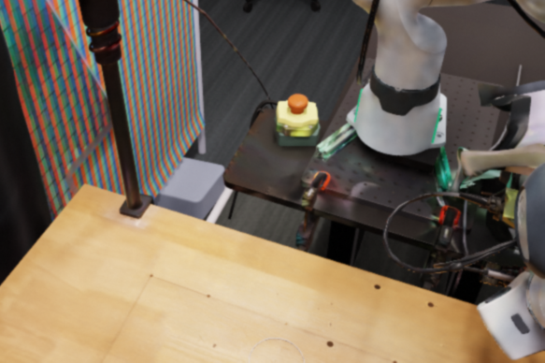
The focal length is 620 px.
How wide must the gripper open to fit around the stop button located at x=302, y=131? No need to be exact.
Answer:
0.1 m.
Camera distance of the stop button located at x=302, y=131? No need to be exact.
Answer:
1.2 m.
